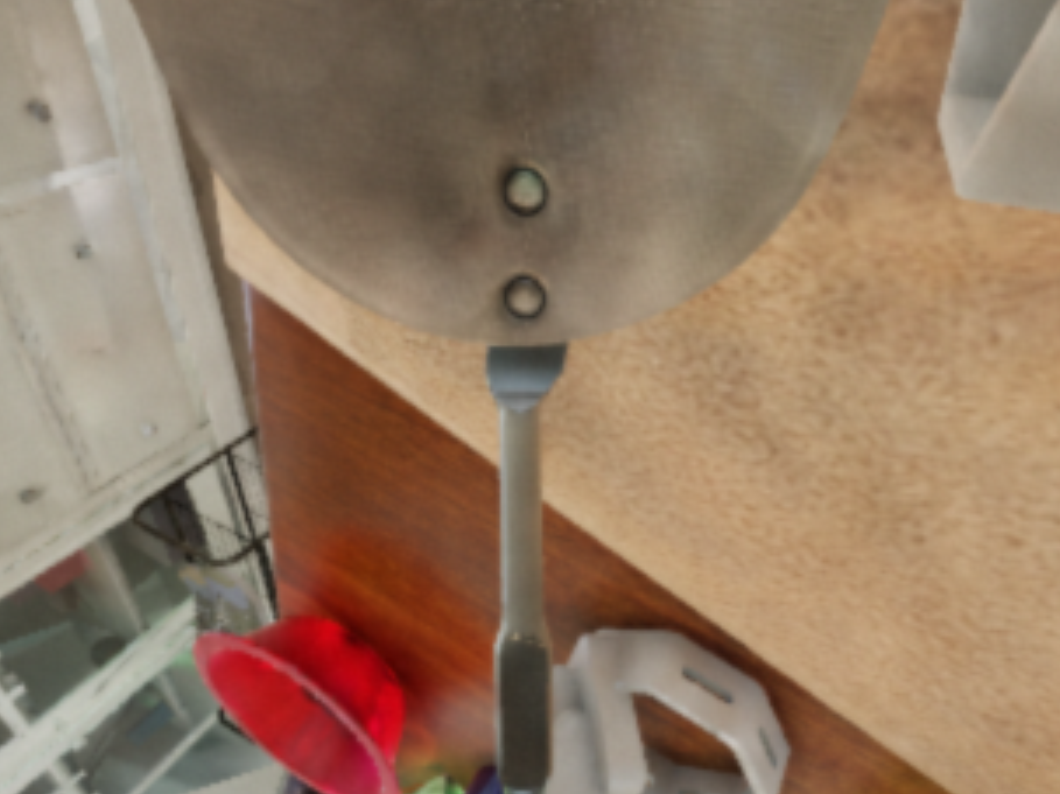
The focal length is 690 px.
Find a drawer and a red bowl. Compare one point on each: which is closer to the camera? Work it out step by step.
Drawer: pixel (1, 12), depth ≈ 107.4 cm
Red bowl: pixel (285, 680), depth ≈ 44.6 cm
Comparison: 44.6 < 107.4
Answer: red bowl
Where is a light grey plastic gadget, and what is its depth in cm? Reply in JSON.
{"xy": [599, 788], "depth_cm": 24.3}
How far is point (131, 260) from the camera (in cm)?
141.6
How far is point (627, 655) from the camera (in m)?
0.27
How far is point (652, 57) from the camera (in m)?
0.06
